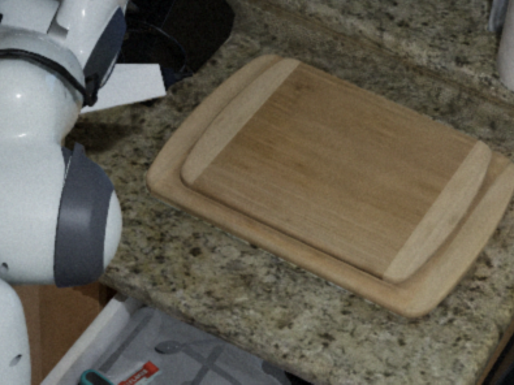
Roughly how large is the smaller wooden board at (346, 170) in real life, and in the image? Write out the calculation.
True span ≈ 36.8 cm
Opposite edges: (220, 111), (459, 223)
Span in the image = √((459 - 220)² + (223 - 111)²) = 264 px
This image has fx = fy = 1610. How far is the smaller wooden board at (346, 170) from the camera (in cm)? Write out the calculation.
Depth = focal length × true span / span in the image = 1610 × 36.8 / 264 = 224.4 cm
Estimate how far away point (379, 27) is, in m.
2.257
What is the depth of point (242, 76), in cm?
228.1
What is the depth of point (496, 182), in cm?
220.7
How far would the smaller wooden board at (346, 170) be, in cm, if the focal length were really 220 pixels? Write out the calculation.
Depth = focal length × true span / span in the image = 220 × 36.8 / 264 = 30.7 cm
